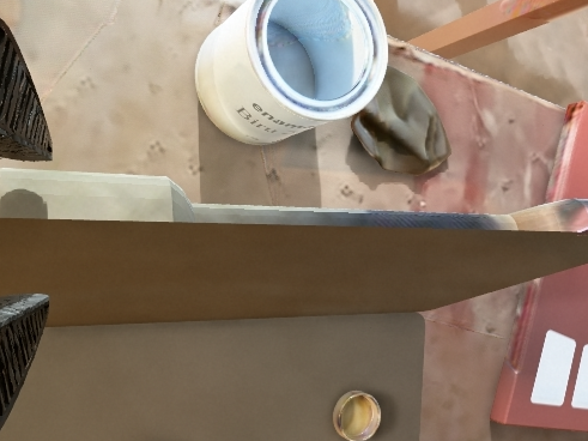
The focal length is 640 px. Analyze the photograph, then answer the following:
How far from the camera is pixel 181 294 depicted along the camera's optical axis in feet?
1.132

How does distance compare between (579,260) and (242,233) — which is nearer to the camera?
(242,233)

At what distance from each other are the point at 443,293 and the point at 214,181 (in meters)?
0.209

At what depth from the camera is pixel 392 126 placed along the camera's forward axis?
1.926ft

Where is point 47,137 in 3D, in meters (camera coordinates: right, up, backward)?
(-0.071, 0.024, -0.183)

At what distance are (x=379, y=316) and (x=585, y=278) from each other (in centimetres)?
28.9

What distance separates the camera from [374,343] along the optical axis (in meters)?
0.517

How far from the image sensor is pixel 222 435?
18.07 inches

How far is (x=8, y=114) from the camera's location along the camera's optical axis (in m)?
0.152

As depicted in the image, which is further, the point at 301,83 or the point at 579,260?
the point at 301,83

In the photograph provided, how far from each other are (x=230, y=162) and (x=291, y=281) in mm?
221

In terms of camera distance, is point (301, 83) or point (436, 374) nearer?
point (301, 83)

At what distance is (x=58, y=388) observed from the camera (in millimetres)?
412

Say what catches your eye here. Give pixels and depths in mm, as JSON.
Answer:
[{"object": "round cap", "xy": [363, 422], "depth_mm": 508}, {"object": "white paint can", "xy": [271, 80], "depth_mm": 432}]

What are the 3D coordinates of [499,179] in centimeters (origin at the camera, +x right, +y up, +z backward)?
(21.4, 4.3, -66.6)

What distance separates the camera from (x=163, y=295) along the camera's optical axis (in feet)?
1.125

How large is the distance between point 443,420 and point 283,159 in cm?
30.1

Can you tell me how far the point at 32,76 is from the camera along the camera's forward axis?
1.555ft
